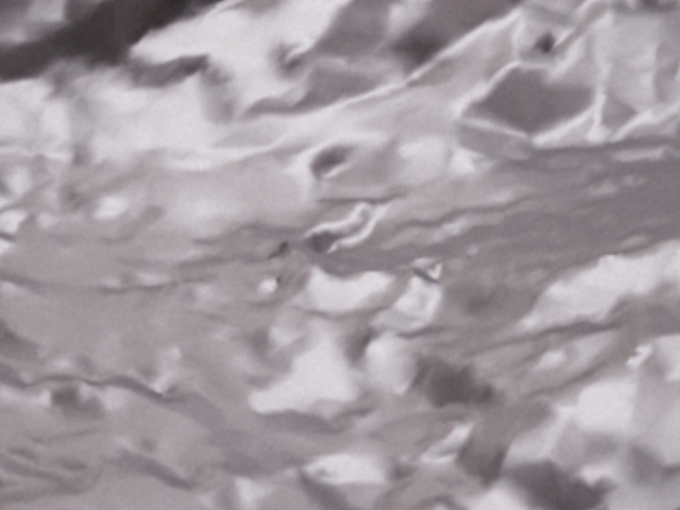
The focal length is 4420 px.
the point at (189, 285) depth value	61.7 cm
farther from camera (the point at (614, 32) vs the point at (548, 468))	the point at (614, 32)
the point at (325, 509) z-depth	56.9 cm
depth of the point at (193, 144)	65.1 cm
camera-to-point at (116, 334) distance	60.9 cm
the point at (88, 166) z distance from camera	64.7 cm
